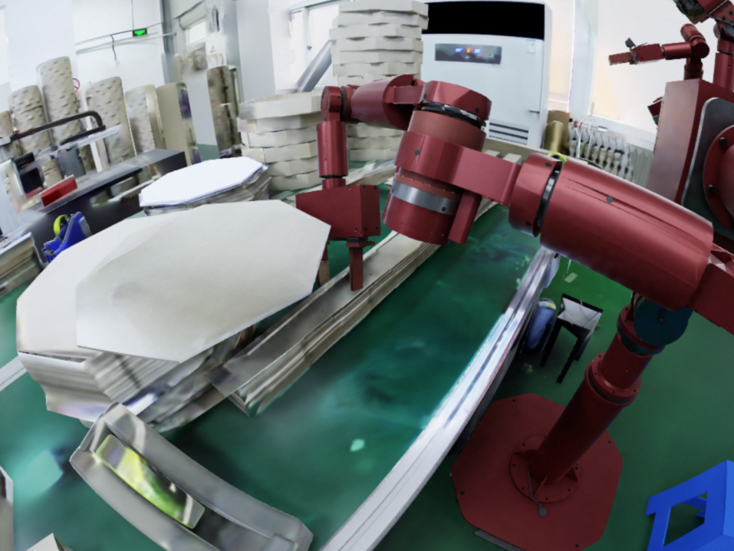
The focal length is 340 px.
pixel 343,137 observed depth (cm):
49.4
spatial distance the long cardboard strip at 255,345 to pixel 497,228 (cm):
65.9
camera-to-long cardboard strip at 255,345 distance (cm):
37.1
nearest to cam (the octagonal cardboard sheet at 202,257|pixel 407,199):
pixel 407,199
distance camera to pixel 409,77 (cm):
33.7
